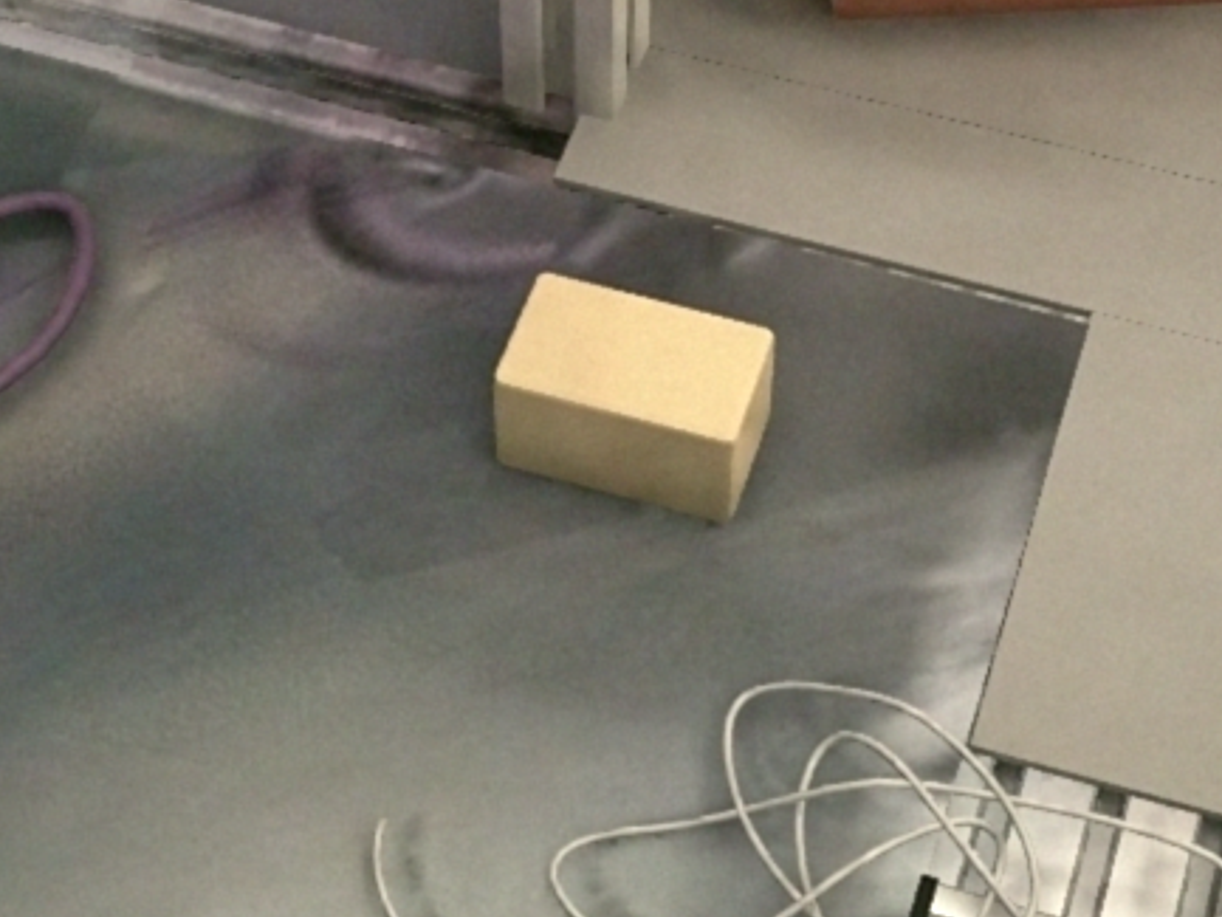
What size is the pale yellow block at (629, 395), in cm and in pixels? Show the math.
Physical span ~ 8.4 cm
Edges: (499, 362), (764, 430)
Apparent span = sqrt((764 - 499)**2 + (430 - 362)**2) = 274 px
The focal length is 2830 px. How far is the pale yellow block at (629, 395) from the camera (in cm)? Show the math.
Depth = focal length * physical span / apparent span = 2830 * 8.4 / 274 = 86.8 cm
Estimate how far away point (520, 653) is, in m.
0.821
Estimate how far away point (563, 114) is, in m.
0.951
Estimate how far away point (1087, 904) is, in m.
0.792
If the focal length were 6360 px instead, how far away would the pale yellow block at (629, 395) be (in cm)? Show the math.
Depth = focal length * physical span / apparent span = 6360 * 8.4 / 274 = 195.0 cm
